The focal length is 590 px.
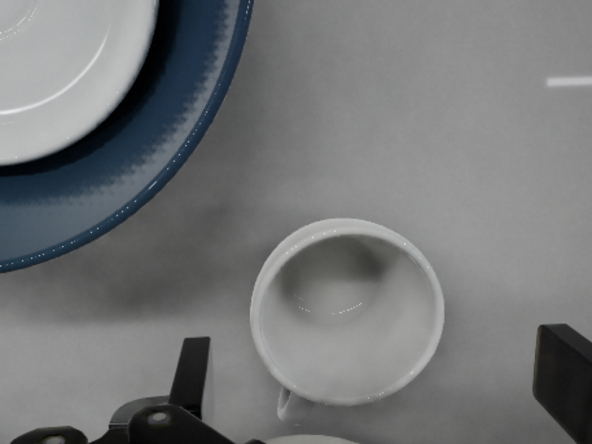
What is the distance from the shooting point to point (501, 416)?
260 millimetres

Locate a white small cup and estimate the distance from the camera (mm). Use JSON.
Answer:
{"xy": [336, 304], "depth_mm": 235}

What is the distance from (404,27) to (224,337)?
0.138 meters

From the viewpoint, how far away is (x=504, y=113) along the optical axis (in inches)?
9.04

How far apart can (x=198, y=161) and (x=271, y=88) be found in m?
0.038

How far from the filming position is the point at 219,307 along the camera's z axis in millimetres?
237

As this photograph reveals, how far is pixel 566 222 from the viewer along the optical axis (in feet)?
0.793

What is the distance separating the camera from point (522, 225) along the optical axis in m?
0.240

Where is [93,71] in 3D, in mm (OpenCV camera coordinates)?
(-69, -51, 197)

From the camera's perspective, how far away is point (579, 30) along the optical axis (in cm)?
22.5

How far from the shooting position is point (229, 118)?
221 mm

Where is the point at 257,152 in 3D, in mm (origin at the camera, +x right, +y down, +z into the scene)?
(-15, -27, 224)

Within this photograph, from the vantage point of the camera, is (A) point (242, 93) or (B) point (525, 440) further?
(B) point (525, 440)

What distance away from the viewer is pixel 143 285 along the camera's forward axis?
9.14 inches

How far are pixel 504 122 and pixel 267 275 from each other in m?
0.114

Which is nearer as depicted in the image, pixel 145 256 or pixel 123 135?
pixel 123 135

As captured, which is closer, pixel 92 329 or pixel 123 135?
pixel 123 135
